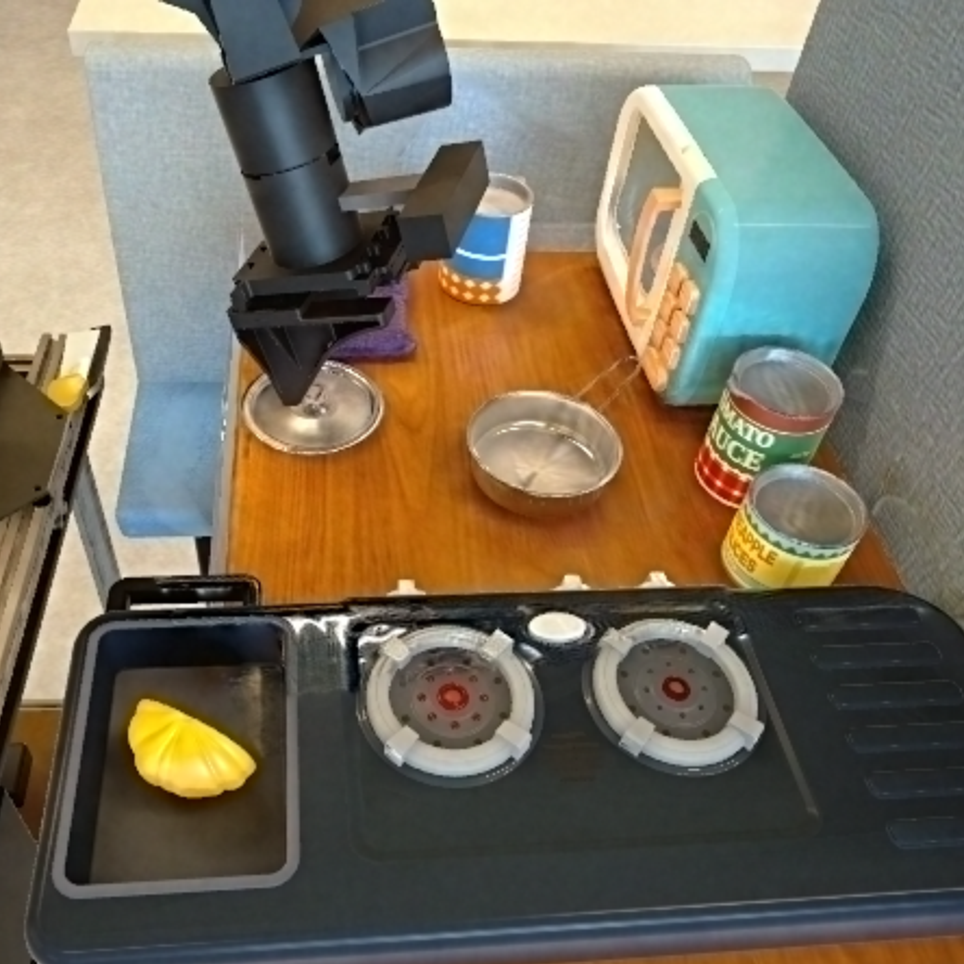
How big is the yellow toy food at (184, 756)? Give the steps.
Real span ≈ 5.8 cm
Endpoints: (128, 728), (240, 784)
Apparent span = √((240 - 128)² + (784 - 728)²) = 125 px
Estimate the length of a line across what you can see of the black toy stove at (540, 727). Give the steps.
Real span ≈ 18.0 cm
Endpoints: (531, 590), (557, 963)
Apparent span = √((557 - 531)² + (963 - 590)²) = 374 px
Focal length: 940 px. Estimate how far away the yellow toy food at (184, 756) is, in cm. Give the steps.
Distance = focal length · real span / apparent span = 940 · 5.8 / 125 = 43.6 cm
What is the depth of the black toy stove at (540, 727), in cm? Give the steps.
Distance = focal length · real span / apparent span = 940 · 18.0 / 374 = 45.2 cm
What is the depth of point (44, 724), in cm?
105.6
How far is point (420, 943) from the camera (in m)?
0.385
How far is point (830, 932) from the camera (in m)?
0.414
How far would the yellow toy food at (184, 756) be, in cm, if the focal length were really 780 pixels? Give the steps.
Distance = focal length · real span / apparent span = 780 · 5.8 / 125 = 36.2 cm
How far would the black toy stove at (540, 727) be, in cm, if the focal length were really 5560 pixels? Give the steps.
Distance = focal length · real span / apparent span = 5560 · 18.0 / 374 = 267.6 cm
